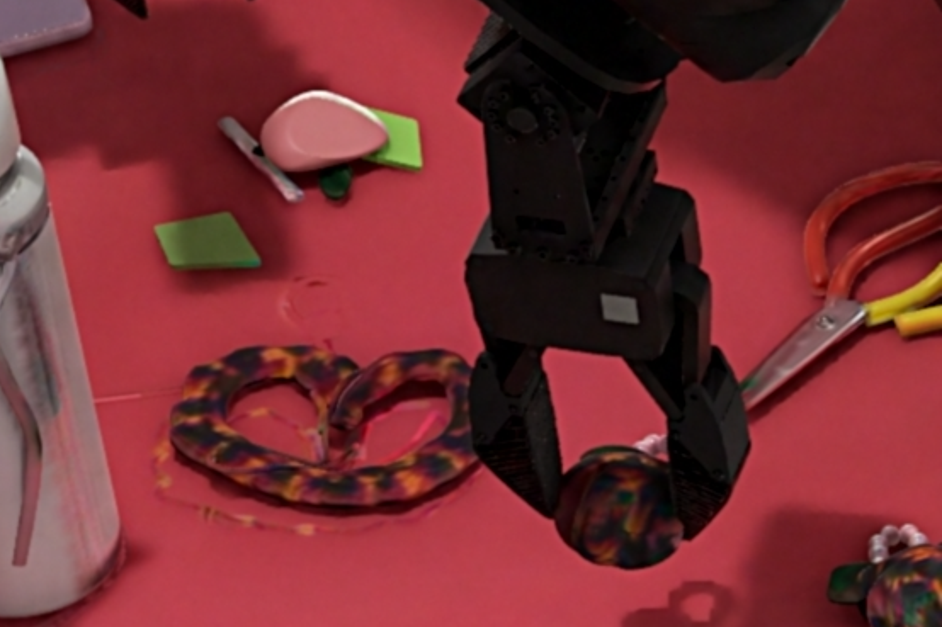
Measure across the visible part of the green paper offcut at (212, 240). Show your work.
True span ≈ 4.0 cm
Opposite edges: (159, 243), (246, 239)
Span in pixels = √((246 - 159)² + (243 - 239)²) = 87 px
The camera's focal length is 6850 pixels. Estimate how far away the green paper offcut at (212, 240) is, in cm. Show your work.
Depth = focal length · true span / span in pixels = 6850 · 4.0 / 87 = 314.9 cm
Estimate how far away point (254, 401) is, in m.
3.030
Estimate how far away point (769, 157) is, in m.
3.112
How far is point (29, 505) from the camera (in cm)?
289.6
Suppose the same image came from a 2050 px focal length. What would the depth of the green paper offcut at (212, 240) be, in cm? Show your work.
Depth = focal length · true span / span in pixels = 2050 · 4.0 / 87 = 94.3 cm
